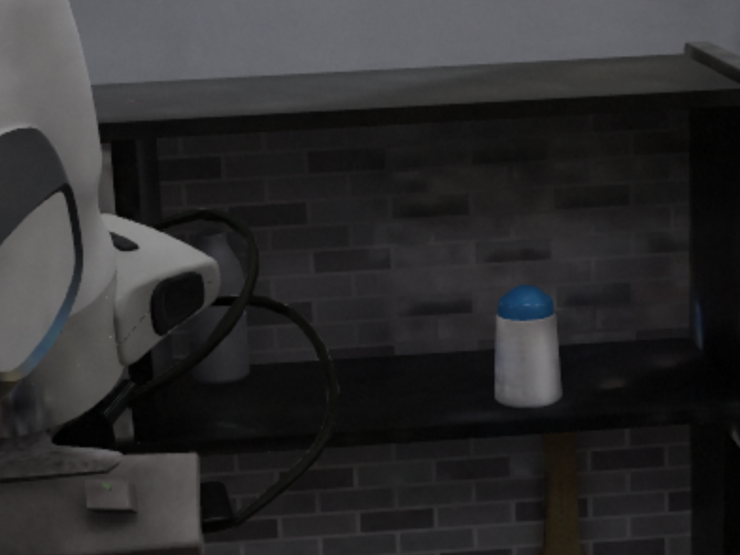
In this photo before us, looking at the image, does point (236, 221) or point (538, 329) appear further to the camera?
point (538, 329)

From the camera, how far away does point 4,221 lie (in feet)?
1.802

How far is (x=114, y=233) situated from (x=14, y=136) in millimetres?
148

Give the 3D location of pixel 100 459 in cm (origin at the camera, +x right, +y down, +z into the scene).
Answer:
(-9.7, 6.5, 64.1)

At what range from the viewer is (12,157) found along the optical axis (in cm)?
57.0

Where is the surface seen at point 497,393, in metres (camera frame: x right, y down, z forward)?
(0.065, 0.059, 0.910)

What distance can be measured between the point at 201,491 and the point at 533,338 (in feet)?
0.962

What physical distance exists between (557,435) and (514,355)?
0.436 feet

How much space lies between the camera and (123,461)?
0.641 metres

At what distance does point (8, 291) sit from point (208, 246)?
0.397m

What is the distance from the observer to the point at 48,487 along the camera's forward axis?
25.03 inches

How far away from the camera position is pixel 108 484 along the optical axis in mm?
627

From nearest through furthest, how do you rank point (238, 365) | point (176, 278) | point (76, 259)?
point (76, 259)
point (176, 278)
point (238, 365)

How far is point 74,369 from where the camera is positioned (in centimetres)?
66.0

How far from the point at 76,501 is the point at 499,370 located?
0.323 metres

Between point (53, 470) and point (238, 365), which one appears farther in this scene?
point (238, 365)

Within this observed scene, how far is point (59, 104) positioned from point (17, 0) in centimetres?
4.2

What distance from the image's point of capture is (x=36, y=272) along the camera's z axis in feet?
1.887

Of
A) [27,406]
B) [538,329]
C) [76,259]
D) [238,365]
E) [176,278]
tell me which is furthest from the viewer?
[238,365]

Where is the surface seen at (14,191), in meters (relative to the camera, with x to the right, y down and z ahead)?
(-0.111, -0.027, 0.560)

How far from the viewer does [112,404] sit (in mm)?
697

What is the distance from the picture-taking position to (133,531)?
626 millimetres
